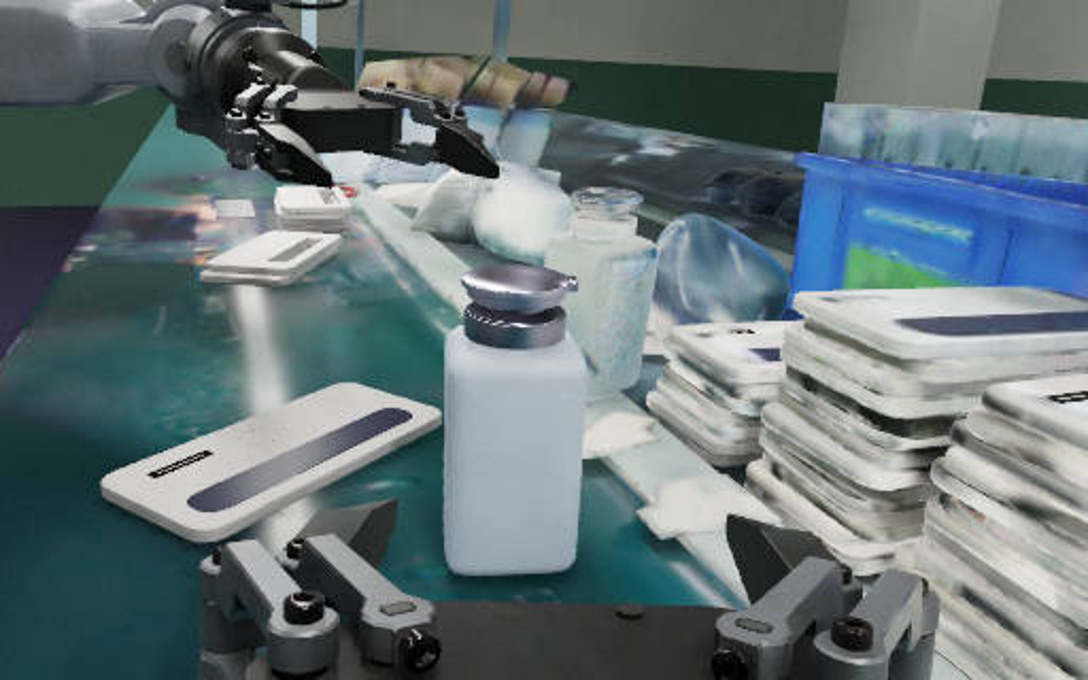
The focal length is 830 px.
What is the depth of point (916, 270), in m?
0.617
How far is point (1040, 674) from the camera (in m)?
0.260
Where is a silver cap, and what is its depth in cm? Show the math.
Location: (508, 315)
Opposite edges: (465, 307), (560, 307)
Size in the image = 560 − 465 = 95 px
True size ≈ 3.7 cm
Depth = focal length × true size / size in the image = 830 × 3.7 / 95 = 32.3 cm
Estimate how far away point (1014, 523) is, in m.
0.275
